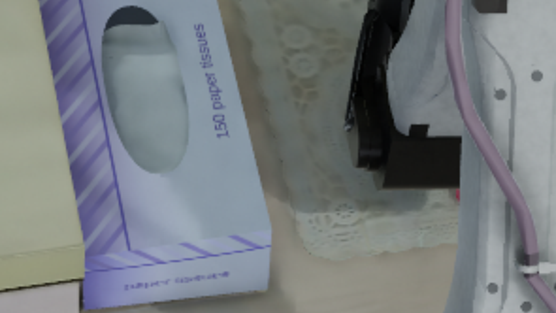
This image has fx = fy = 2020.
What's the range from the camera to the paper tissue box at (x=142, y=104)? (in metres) About 1.176 meters
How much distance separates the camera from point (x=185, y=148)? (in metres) About 1.163 meters
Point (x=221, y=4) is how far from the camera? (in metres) About 1.297 meters
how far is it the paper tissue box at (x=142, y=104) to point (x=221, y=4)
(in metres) About 0.145 meters
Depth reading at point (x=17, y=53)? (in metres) About 1.138 meters
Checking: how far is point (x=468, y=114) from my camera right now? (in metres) About 0.907 meters
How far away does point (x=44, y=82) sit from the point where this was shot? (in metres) About 1.129 meters
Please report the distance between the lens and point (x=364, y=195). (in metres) About 1.228 meters
